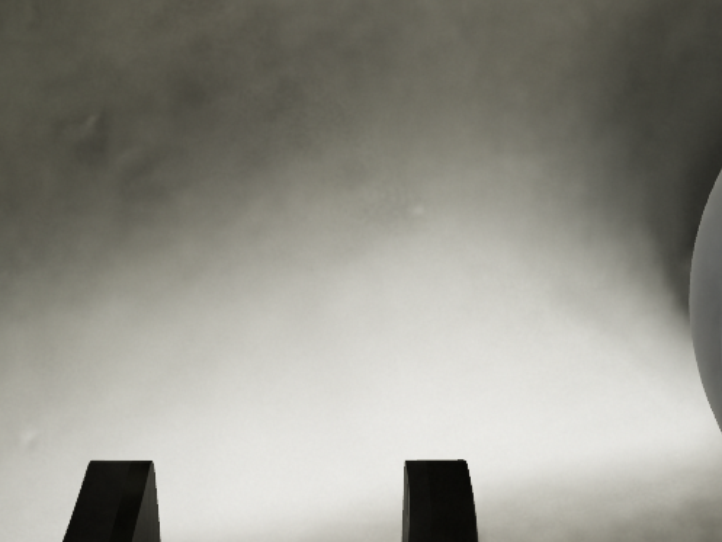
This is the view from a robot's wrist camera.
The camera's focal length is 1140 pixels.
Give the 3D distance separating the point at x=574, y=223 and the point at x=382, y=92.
The Euclidean distance from the point at x=574, y=223 to the point at x=382, y=92 measures 4.9 cm.

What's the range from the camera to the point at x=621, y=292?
Measured from the camera, the point at x=621, y=292 is 24.6 cm away.

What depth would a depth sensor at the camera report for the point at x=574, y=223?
The camera is separated from the point at x=574, y=223 by 24.1 cm.

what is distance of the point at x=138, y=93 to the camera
Seen from the camera, the point at x=138, y=93 lies at a depth of 22.2 cm.

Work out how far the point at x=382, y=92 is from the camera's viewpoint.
Relative to the camera, the point at x=382, y=92 sits at a depth of 22.9 cm.

